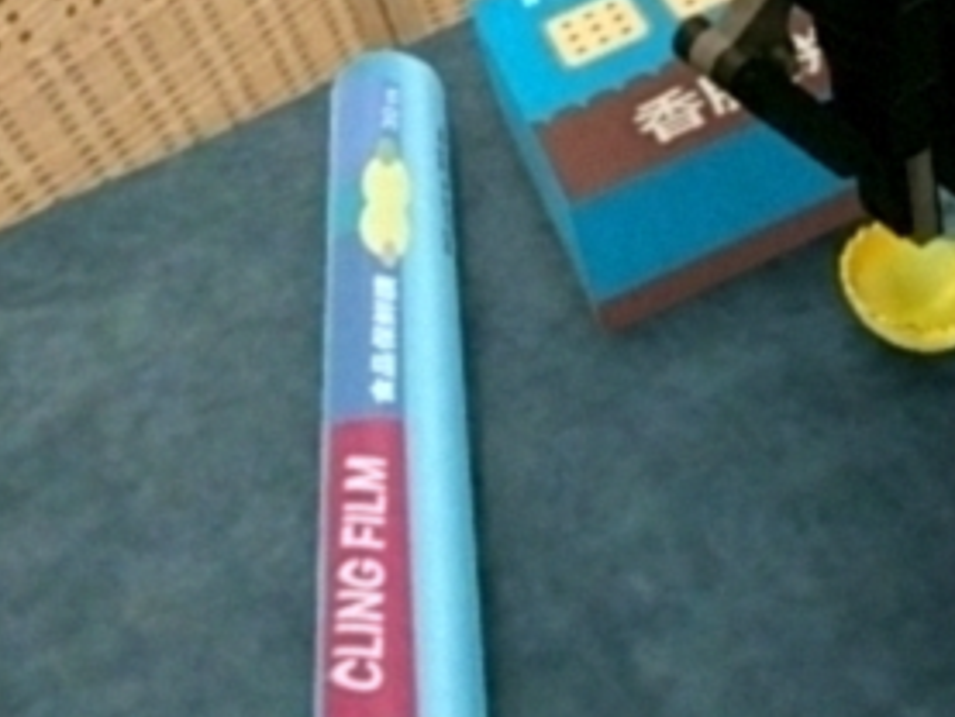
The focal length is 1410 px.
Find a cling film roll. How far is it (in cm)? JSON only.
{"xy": [377, 577], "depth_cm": 37.1}
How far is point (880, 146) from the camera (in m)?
0.367
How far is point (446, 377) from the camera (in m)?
0.433
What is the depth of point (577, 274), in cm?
49.1
